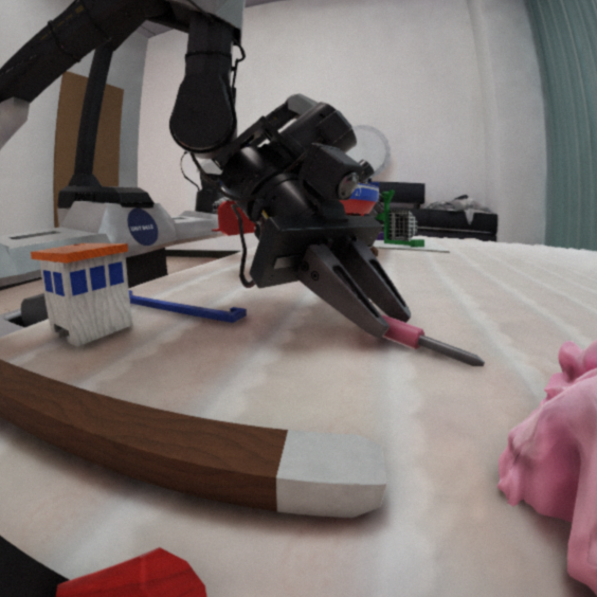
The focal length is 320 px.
**Depth reading at the mast near x=273, y=480? Report lengths in centimetres. Leave out the unit.**
7.7

**Find the depth of the long thin blue bar near x=167, y=306. Report lengths in centimetres. Leave out the unit.**
26.8

**distance from camera to the wheelhouse near x=100, y=295? Report lengths in centimetres. Leave out the unit.**
20.0

**What's the camera depth reading for the spot at x=278, y=387? Report lengths in centimetres. Leave out the unit.**
15.6

